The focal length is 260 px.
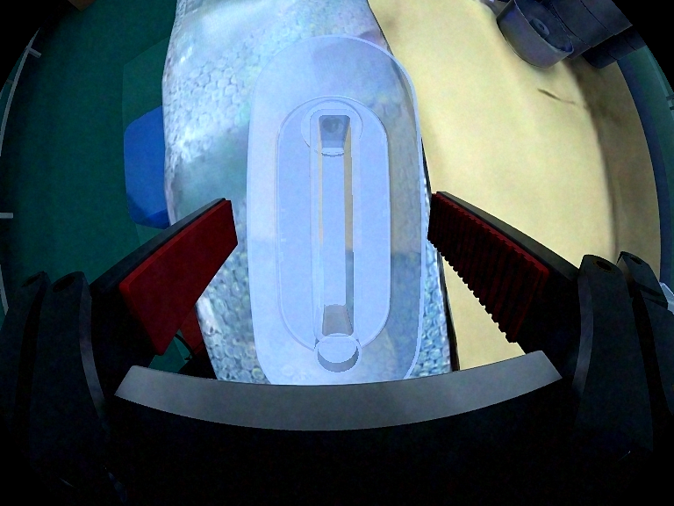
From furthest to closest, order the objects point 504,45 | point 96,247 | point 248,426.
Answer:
1. point 96,247
2. point 504,45
3. point 248,426

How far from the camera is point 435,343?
0.20 meters

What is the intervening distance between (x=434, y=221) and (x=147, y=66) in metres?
1.57

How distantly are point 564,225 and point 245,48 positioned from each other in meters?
0.35

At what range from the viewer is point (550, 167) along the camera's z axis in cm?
18.2

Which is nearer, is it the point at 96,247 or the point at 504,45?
the point at 504,45

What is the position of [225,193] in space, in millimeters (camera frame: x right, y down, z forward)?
(-84, -45, 180)

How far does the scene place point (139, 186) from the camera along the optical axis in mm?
461

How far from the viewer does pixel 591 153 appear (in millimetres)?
182

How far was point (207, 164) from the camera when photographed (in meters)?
0.18

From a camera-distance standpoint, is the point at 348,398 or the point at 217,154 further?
the point at 217,154

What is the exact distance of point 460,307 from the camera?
0.18 metres

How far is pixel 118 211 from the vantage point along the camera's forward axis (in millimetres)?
883

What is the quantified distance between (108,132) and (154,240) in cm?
150.0

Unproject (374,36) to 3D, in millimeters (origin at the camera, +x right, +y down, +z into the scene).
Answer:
(34, -195, 173)

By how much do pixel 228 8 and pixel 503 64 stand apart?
0.944 ft

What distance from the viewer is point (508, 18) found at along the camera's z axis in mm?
145
